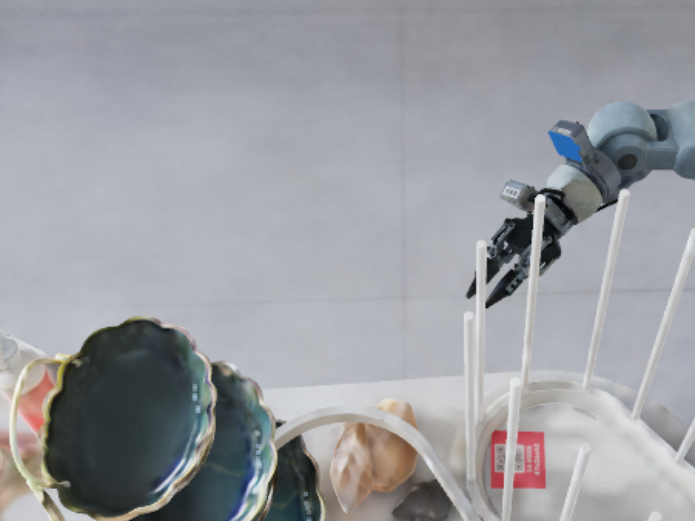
Q1. Is the surface at (612, 461) more than 200 cm from where the picture was taken?
A: Yes
B: No
A1. B

Q2. Would you say the surface at (410, 483) is behind the surface at (181, 406), depth-wise, from the camera's view?
A: Yes
B: No
A2. A

Q3. Work out how far the dish at (150, 413) is from the camera's viewpoint.
A: 131 cm
B: 91 cm
A3. B

Q4. Taking depth into account, what's the distance between the surface at (181, 406) and the dish at (150, 413)? No need to be exact.
A4. 3 cm

